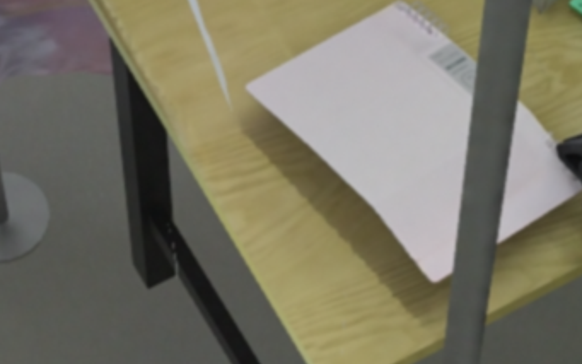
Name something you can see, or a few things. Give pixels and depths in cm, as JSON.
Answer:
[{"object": "pale pink spiral notebook", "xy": [391, 142], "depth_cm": 244.0}]

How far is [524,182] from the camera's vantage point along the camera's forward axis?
244.2cm

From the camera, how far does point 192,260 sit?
3090 millimetres

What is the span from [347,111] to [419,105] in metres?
0.065

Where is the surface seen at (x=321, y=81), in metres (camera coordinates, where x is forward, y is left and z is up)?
(2.485, -0.027, 0.090)

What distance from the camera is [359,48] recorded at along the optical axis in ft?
8.248

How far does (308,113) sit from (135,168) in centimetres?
59.0

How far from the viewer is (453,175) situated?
2427 mm

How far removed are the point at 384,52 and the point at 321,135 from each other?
0.394 feet

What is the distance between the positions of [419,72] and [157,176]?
0.624 m

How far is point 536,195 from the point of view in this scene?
8.000ft

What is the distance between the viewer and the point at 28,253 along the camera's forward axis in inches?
129.67

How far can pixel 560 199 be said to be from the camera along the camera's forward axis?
244.3 cm

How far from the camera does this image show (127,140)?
2.992m

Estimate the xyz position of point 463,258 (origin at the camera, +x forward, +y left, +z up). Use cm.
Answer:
(162.4, -10.1, -4.5)
